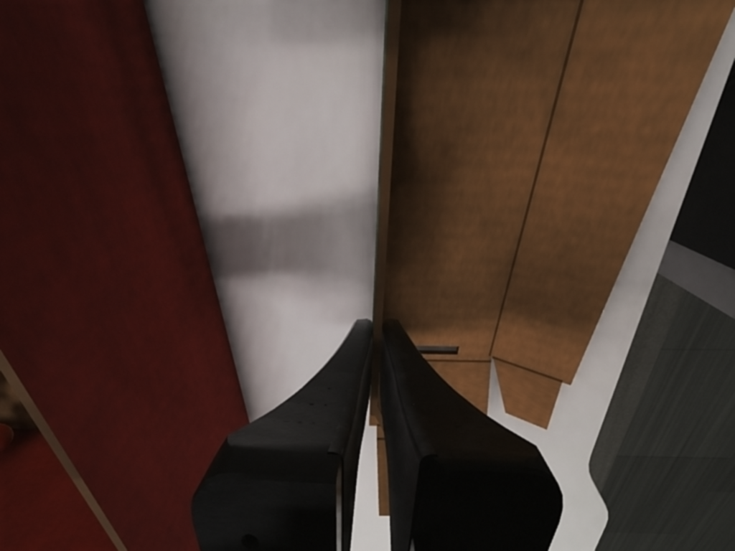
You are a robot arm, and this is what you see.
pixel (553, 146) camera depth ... 105 millimeters
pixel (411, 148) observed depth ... 107 millimeters
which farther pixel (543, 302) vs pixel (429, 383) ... Pixel (543, 302)
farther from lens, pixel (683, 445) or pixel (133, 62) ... Pixel (683, 445)
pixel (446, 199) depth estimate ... 114 millimeters
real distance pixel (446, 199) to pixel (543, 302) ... 54 millimeters
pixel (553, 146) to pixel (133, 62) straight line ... 124 millimeters
